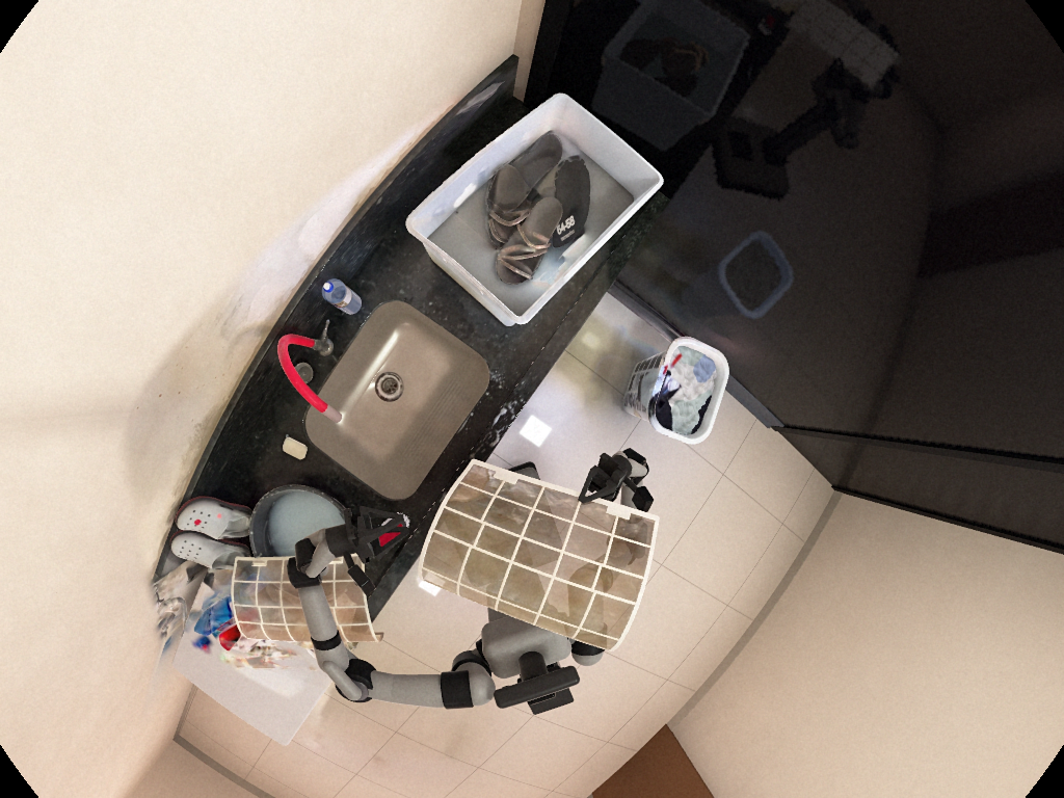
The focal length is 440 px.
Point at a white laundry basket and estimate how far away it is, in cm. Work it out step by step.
Pixel: (683, 408)
Edge pixels: (660, 433), (694, 338)
Apparent span = √((694 - 660)² + (433 - 338)²) = 101 px
Real span ≈ 40.7 cm
Depth = focal length · real span / apparent span = 440 · 40.7 / 101 = 177.3 cm
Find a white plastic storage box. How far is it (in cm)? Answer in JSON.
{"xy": [464, 207], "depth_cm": 100.8}
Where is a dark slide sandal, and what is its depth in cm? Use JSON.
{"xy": [528, 171], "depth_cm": 101.8}
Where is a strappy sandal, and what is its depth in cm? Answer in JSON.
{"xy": [537, 223], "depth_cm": 101.1}
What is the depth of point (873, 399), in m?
1.302
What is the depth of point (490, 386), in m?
1.172
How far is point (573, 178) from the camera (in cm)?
103.5
